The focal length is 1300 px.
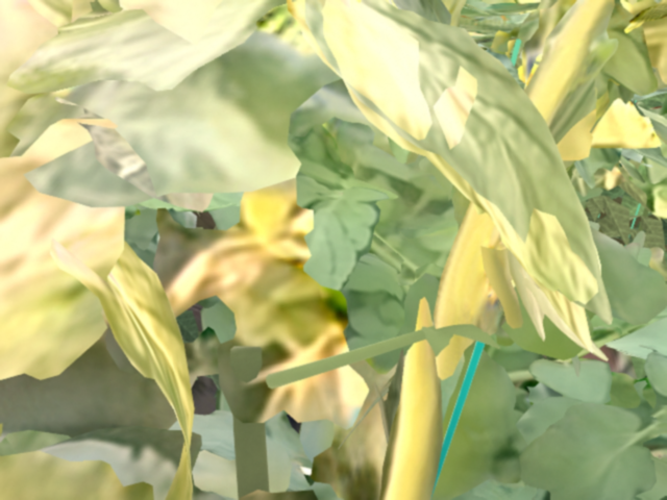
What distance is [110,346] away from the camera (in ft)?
1.220

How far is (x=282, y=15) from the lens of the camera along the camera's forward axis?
0.739ft

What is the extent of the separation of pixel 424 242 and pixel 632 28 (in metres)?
0.545

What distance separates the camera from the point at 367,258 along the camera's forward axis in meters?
0.870

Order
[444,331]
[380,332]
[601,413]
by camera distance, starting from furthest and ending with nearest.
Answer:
[380,332]
[601,413]
[444,331]

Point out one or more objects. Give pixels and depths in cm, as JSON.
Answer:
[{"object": "small green side shoot", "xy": [303, 372], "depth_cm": 36.8}]

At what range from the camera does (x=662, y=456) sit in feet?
3.242

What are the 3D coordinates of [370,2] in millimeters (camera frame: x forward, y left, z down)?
(234, -7, -45)

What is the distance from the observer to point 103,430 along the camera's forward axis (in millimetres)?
407

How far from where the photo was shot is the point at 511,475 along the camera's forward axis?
1.781ft

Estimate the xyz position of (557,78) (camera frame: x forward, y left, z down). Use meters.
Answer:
(0.319, -0.055, -0.042)

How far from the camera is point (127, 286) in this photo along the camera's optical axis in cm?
24.5

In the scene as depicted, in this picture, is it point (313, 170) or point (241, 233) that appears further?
point (313, 170)

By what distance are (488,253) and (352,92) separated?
136 mm

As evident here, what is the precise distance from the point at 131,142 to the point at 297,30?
34 mm

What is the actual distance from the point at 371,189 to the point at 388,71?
0.590m

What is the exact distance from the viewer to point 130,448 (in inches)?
15.74

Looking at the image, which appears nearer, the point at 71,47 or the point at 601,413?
the point at 71,47
